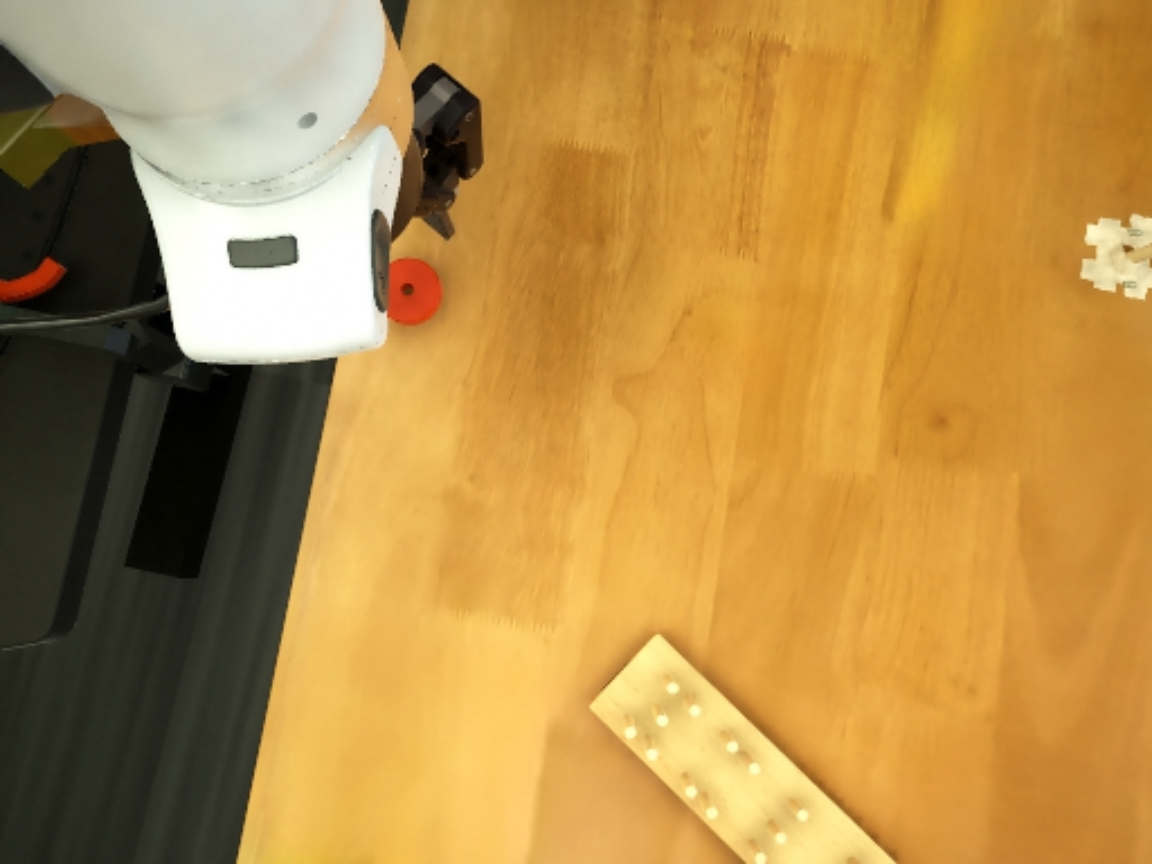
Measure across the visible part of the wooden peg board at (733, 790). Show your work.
Physical size ~ 5.1 cm
Edges: (704, 820), (775, 747)
Apparent size = sqrt((775 - 704)**2 + (820 - 747)**2) = 102 px
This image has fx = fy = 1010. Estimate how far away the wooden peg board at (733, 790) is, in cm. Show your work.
Distance from the camera = focal length * physical size / apparent size = 1010 * 5.1 / 102 = 50.5 cm
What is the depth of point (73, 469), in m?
0.532
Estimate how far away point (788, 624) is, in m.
0.532
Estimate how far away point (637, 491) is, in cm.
54.4
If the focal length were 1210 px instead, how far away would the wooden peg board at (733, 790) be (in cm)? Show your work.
Distance from the camera = focal length * physical size / apparent size = 1210 * 5.1 / 102 = 60.5 cm
